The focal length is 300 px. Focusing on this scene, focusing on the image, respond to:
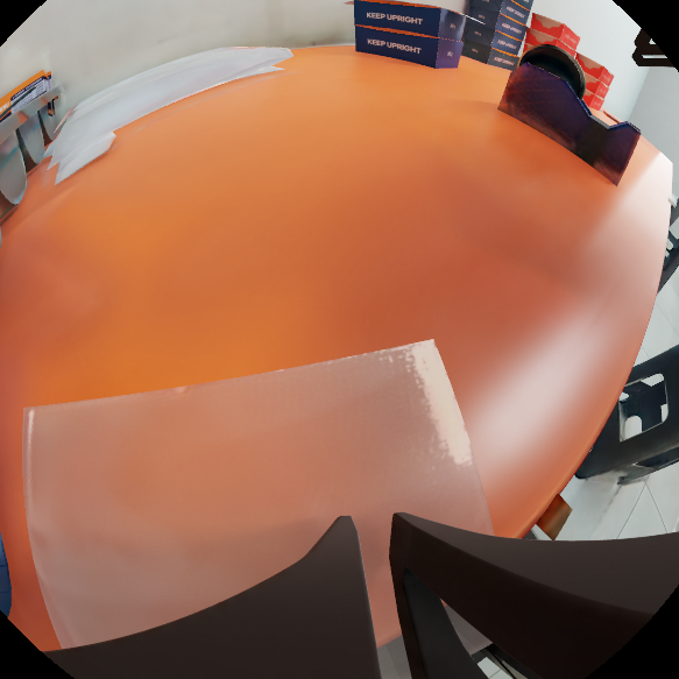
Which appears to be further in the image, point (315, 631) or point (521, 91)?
point (521, 91)

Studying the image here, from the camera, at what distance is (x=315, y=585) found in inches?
0.84

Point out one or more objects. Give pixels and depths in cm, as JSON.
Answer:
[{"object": "navy food box", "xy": [496, 35], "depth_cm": 42.4}, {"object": "tape dispenser", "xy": [530, 91], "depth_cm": 19.1}, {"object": "dark blue food box", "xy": [437, 57], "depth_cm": 31.4}]

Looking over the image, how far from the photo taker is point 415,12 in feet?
0.831

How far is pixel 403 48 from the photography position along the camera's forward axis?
32.7cm

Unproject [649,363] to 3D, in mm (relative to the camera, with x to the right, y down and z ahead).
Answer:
(969, 89, 571)

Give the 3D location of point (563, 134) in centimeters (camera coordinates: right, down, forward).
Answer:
(23.9, -21.1, 19.8)

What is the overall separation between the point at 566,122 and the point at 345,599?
0.378 meters

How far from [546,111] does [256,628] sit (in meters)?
0.387

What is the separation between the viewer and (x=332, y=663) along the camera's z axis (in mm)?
9

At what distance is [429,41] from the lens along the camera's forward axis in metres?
0.292

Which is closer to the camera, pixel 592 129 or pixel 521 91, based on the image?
pixel 592 129

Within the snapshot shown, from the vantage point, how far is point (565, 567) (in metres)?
0.015

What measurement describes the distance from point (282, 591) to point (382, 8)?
2.073ft

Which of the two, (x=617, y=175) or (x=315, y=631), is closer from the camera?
(x=315, y=631)

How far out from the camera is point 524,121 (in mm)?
222

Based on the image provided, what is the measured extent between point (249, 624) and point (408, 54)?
61.1cm

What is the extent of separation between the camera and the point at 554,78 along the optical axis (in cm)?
16.0
